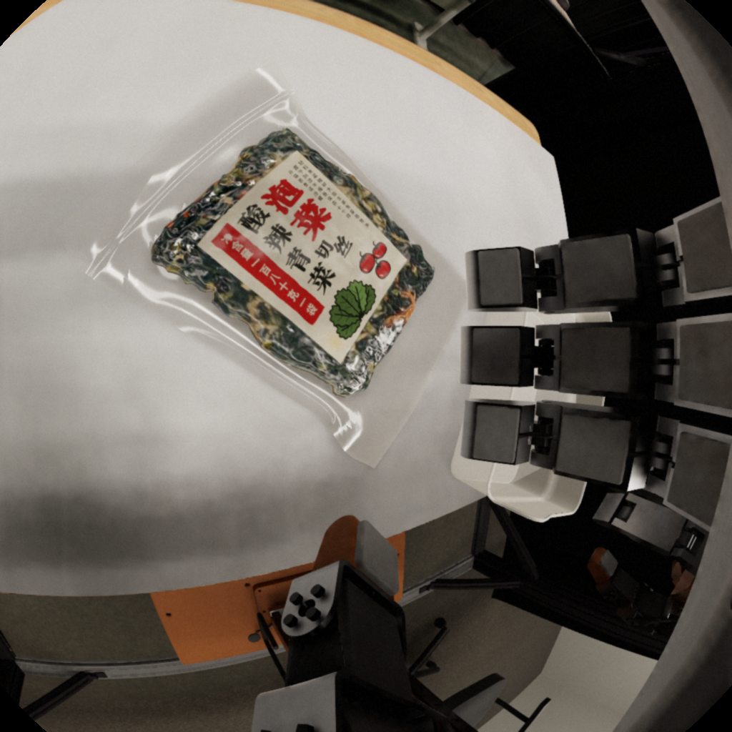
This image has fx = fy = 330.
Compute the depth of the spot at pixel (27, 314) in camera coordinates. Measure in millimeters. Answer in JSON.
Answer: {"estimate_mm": 125}
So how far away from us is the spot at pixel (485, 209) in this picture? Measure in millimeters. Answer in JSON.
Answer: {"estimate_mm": 325}
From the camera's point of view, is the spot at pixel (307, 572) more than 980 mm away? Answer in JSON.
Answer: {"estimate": false}
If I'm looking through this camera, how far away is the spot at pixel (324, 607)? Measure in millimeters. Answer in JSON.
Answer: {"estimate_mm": 71}
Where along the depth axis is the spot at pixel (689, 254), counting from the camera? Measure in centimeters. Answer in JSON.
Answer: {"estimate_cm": 7}
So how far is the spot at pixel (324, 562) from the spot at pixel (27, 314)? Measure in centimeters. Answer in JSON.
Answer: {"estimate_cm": 21}
